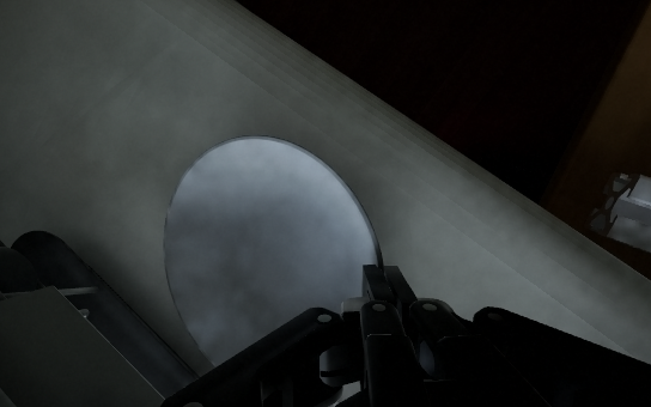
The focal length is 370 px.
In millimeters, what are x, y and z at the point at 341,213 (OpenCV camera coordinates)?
(8, 5, 191)

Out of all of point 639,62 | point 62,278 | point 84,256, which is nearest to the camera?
point 639,62

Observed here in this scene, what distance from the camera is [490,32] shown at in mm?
1012

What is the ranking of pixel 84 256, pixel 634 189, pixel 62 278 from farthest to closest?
pixel 84 256 → pixel 62 278 → pixel 634 189

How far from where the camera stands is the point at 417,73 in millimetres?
1074

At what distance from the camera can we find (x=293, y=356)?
0.321 feet

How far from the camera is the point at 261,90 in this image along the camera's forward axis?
242 millimetres

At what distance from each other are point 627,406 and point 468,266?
130 millimetres

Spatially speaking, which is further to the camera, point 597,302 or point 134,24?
point 134,24

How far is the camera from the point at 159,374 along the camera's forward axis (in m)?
0.264

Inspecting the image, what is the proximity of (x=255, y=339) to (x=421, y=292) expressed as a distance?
10.3cm

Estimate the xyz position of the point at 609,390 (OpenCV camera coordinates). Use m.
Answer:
(0.068, 0.045, 0.092)

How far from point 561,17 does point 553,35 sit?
4.3 cm

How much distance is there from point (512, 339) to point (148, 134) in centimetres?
26.2

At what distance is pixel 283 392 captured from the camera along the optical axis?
9.5cm

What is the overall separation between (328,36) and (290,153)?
3.511 feet

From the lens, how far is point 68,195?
30.2 centimetres

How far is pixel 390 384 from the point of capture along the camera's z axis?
0.079 m

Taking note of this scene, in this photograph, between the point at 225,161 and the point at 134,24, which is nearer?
the point at 225,161

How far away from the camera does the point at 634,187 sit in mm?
224

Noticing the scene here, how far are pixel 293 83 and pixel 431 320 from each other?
6.85 inches

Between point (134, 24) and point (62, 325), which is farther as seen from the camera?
point (134, 24)

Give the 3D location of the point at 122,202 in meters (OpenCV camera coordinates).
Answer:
(-0.159, 0.000, 0.286)
